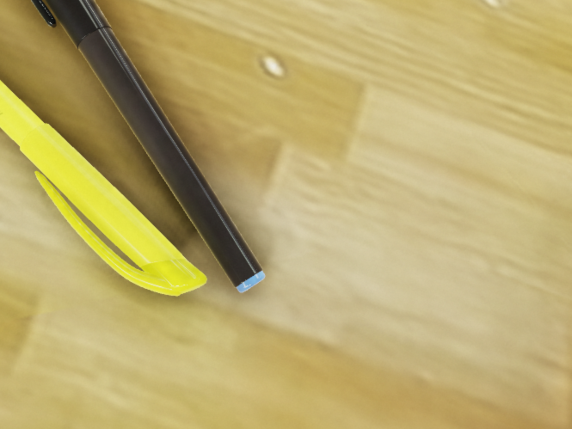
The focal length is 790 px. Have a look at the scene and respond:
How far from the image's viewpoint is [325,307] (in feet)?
0.757

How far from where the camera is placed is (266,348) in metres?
0.226

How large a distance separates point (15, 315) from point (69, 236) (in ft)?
0.086

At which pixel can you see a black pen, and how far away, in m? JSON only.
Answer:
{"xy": [168, 164], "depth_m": 0.222}

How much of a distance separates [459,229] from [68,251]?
116 millimetres

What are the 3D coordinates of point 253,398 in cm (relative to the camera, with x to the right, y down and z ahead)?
(-0.9, 5.2, 22.3)

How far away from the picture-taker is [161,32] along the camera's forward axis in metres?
0.241

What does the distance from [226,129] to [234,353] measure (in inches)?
2.62

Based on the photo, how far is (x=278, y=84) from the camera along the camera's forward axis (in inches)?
9.54

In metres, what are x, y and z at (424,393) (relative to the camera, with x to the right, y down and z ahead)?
(0.040, 0.052, 0.230)

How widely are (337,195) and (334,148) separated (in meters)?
0.015

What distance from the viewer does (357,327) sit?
0.231m

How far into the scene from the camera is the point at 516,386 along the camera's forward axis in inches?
9.19

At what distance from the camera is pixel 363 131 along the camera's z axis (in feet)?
0.797

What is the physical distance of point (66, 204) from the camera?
0.217m

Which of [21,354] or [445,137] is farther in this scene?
[445,137]

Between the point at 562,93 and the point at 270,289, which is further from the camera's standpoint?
the point at 562,93
